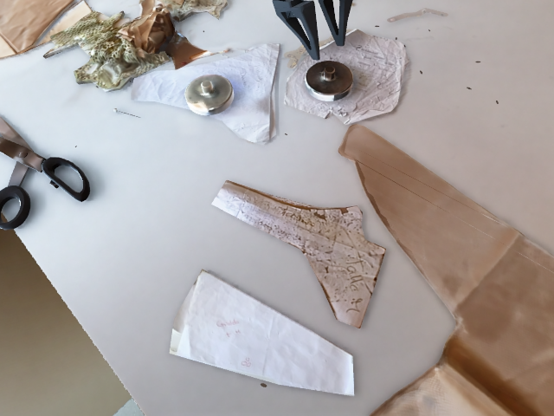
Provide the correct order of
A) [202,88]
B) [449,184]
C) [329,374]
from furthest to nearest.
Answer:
[202,88] > [449,184] > [329,374]

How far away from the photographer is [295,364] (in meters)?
0.356

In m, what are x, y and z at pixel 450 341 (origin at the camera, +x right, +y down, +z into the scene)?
(0.174, 0.133, 0.356)

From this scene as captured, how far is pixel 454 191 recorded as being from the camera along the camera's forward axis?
43.3 centimetres

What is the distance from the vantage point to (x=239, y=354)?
36.4 centimetres

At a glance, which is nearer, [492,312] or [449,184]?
[492,312]

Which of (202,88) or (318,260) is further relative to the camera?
(202,88)

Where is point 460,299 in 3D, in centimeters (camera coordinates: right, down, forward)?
(19.4, 9.6, 37.4)

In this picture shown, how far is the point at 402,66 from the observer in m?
0.534

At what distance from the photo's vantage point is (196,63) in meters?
0.564

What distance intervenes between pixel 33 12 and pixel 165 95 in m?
0.331

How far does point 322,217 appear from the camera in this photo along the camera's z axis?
1.405 ft

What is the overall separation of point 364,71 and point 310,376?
0.423 metres

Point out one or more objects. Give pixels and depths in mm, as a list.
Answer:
- dark metal weight [323, 85]: 508 mm
- flat reddish-brown scrap [185, 55]: 577 mm

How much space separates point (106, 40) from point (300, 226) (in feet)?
1.447

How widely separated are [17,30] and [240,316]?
0.623 metres

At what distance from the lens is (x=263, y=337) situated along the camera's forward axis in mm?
370

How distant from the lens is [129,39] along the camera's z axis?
1.875 feet
